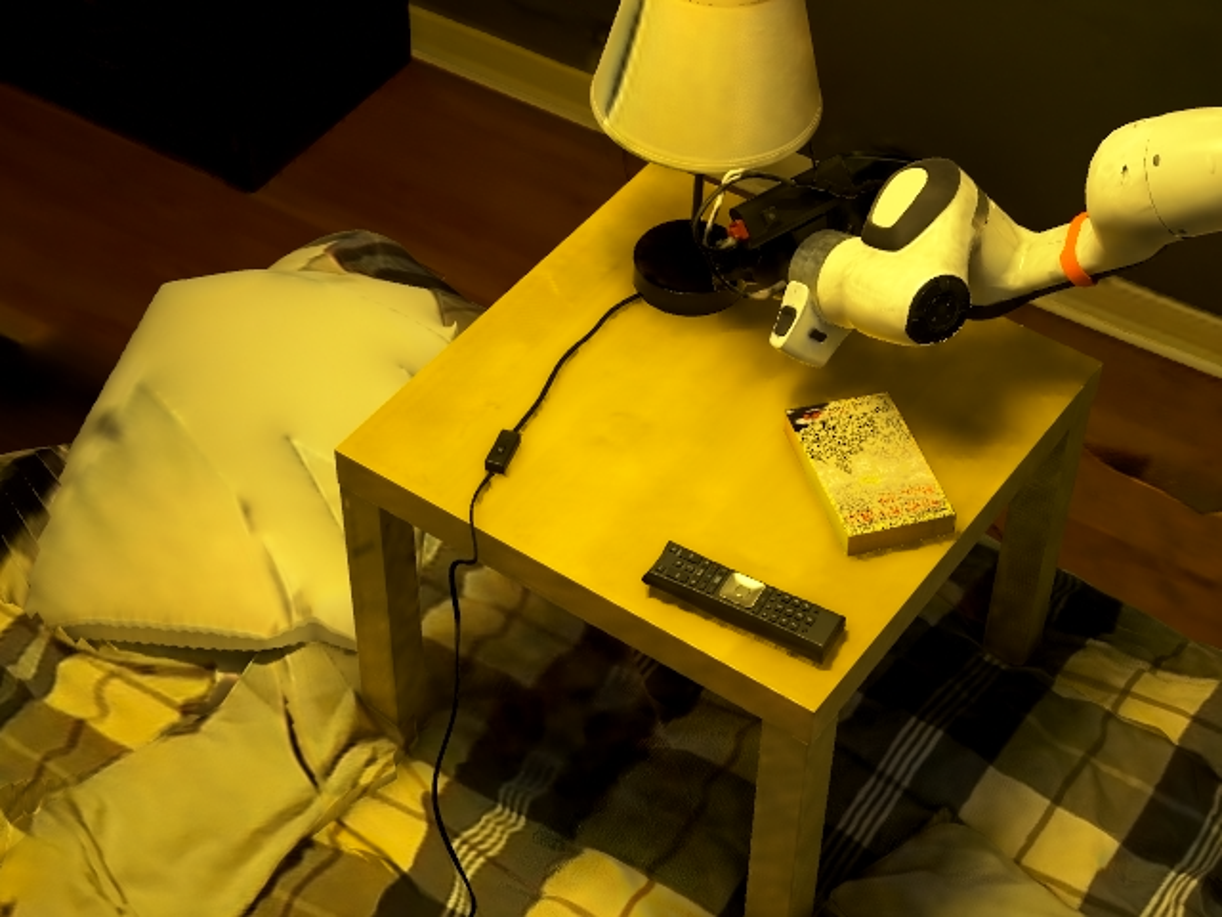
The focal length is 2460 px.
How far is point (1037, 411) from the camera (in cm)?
243.1
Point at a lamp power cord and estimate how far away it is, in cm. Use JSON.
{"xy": [499, 459], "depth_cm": 235.7}
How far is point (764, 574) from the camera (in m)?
2.280
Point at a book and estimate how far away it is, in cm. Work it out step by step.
Location: (867, 446)
Opposite edges: (817, 497), (918, 447)
Size in pixels = √((918 − 817)² + (497 − 447)²) = 113 px
True size ≈ 11.1 cm
Depth = focal length × true size / size in pixels = 2460 × 11.1 / 113 = 241.6 cm
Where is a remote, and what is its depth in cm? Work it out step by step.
Location: (734, 587)
Opposite edges: (655, 562), (835, 641)
Size in pixels = √((835 − 655)² + (641 − 562)²) = 197 px
True size ≈ 18.1 cm
Depth = focal length × true size / size in pixels = 2460 × 18.1 / 197 = 226.0 cm
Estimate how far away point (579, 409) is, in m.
2.426
